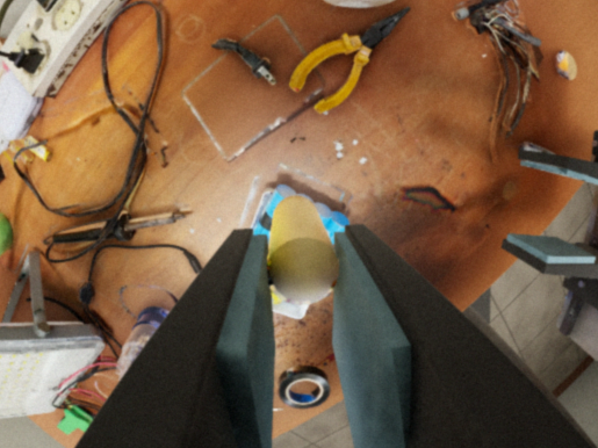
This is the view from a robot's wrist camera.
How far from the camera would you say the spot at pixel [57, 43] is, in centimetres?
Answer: 21.3
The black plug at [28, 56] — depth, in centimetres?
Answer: 19.2
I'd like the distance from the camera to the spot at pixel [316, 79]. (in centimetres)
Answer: 28.1
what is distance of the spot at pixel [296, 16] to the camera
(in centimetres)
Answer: 26.2
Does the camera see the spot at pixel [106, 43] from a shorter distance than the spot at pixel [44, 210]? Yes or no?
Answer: yes
